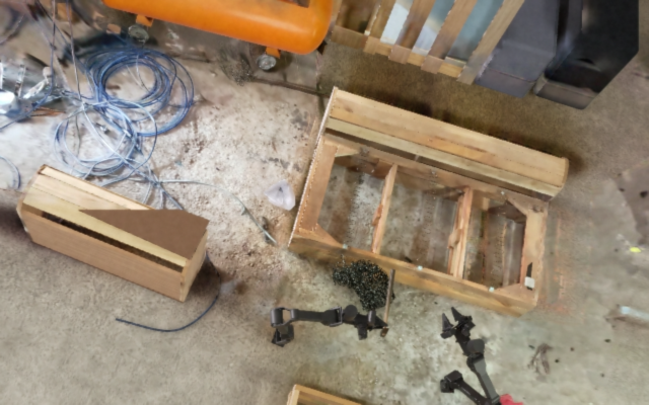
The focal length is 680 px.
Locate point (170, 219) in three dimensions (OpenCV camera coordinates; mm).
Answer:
(-683, 74, 3030)

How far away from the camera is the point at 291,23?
3.635 meters

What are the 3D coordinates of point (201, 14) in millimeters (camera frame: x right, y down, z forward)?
(-658, -1004, 3637)

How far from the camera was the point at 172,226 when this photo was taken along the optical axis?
9.890 ft

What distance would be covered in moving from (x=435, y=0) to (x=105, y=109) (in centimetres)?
188.9

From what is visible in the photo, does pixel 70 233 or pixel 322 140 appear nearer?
pixel 70 233

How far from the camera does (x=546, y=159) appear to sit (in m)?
3.590

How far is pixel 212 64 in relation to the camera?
3.948 metres

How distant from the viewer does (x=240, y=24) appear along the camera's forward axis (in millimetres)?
3661

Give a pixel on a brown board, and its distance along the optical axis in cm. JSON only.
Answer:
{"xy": [171, 222], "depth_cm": 302.4}

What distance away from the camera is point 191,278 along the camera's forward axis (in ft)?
10.558

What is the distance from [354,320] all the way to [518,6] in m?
1.921

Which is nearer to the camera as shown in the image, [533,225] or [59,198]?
[59,198]

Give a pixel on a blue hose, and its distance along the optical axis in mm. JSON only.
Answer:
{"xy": [107, 97], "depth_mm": 3692}

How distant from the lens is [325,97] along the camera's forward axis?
13.090ft

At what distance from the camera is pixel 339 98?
3508 millimetres

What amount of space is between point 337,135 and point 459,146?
2.364 ft

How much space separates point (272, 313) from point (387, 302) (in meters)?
0.532
